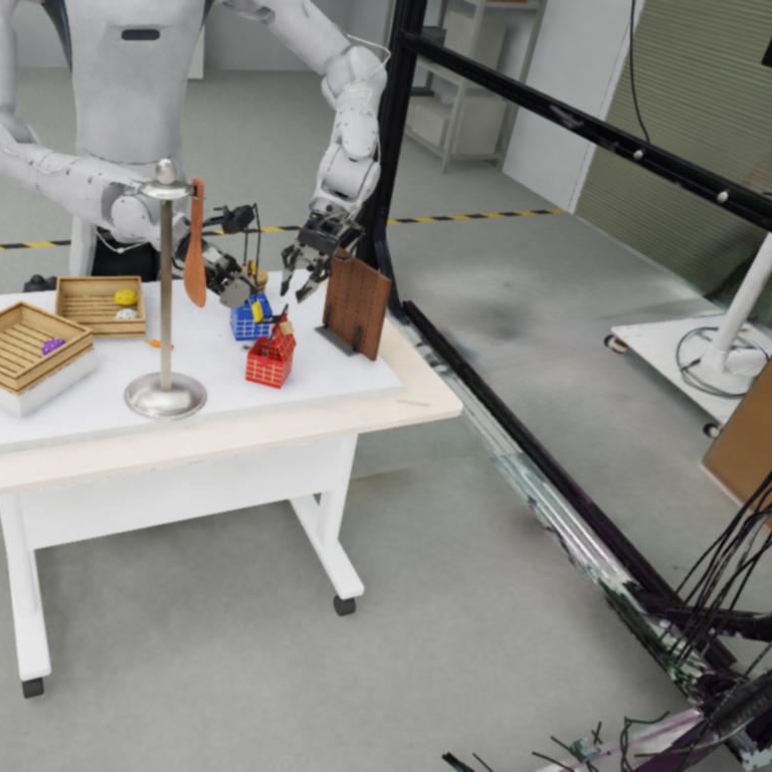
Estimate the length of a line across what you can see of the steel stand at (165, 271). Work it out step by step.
Physical span ~ 44.9 cm
Opposite edges: (165, 158), (165, 421)
Span in the image = 421 - 158 = 263 px
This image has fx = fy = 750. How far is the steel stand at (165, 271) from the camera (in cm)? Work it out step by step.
Distance = focal length * physical span / span in the image = 750 * 44.9 / 263 = 128.0 cm
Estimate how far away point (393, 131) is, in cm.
278.5
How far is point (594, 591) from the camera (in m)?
1.92
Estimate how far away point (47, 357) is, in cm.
127.5
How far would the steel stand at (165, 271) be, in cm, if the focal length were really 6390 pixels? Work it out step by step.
Distance = focal length * physical span / span in the image = 6390 * 44.9 / 263 = 1090.9 cm
